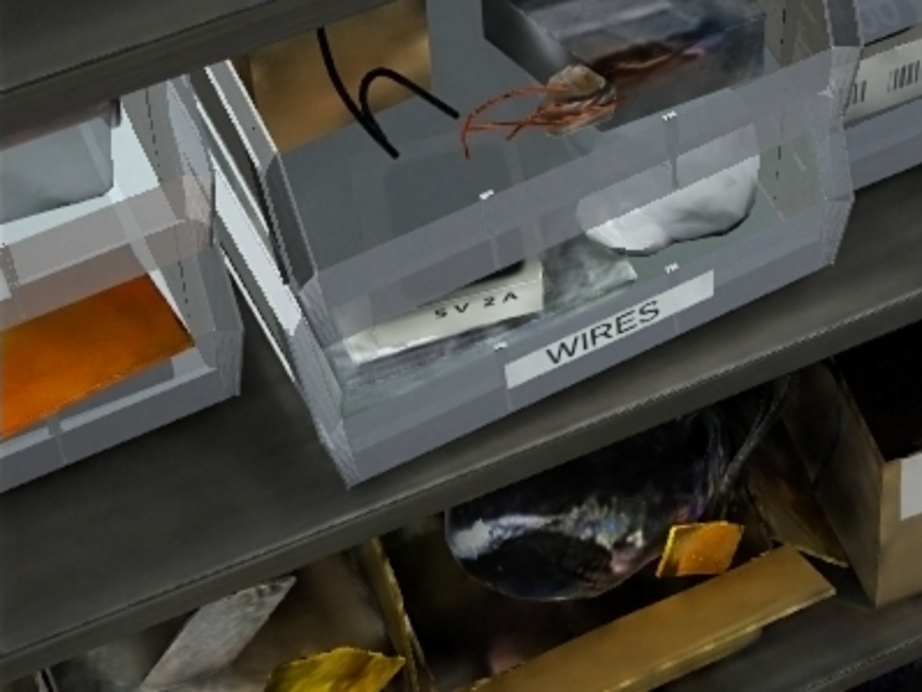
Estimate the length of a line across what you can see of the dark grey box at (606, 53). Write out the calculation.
Actual size ≈ 12.3 cm
Opposite edges: (503, 51), (764, 57)
Size in the image = √((764 − 503)² + (57 − 51)²) = 261 px
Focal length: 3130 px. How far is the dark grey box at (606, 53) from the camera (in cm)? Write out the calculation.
Depth = focal length × actual size ÷ size in the image = 3130 × 12.3 ÷ 261 = 147.5 cm
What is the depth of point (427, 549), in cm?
189.9
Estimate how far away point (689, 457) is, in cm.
173.2
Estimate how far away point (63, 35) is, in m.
1.148
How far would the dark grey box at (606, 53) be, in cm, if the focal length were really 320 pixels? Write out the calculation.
Depth = focal length × actual size ÷ size in the image = 320 × 12.3 ÷ 261 = 15.1 cm
